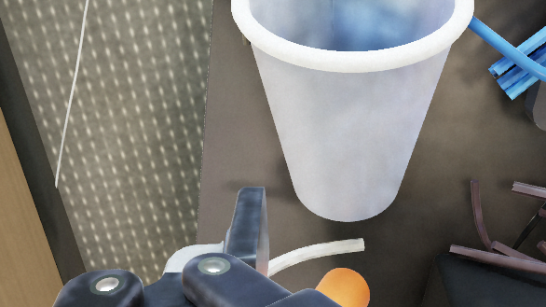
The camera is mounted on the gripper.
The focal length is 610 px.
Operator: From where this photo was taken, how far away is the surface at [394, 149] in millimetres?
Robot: 238
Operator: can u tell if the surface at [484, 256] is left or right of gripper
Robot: right
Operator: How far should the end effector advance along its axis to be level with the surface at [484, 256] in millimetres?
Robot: 123
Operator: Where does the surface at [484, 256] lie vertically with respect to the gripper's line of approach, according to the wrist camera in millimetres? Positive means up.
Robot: -89
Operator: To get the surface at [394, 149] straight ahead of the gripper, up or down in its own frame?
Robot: down
